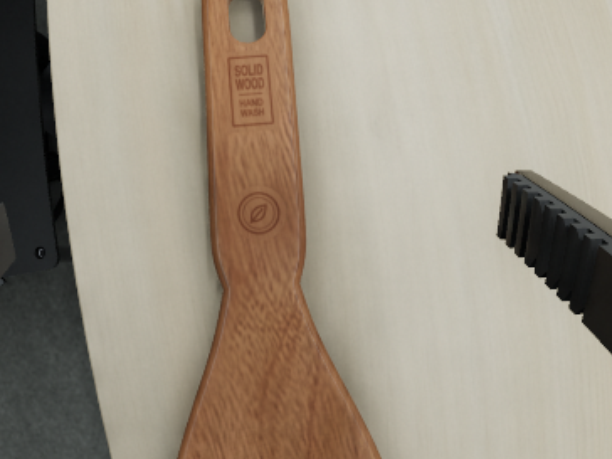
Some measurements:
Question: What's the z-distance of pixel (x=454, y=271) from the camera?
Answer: Approximately 162 mm.

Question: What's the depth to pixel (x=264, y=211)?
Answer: Approximately 148 mm.

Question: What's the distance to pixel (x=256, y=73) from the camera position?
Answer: Approximately 149 mm.

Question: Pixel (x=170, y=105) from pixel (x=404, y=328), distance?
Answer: Approximately 94 mm.

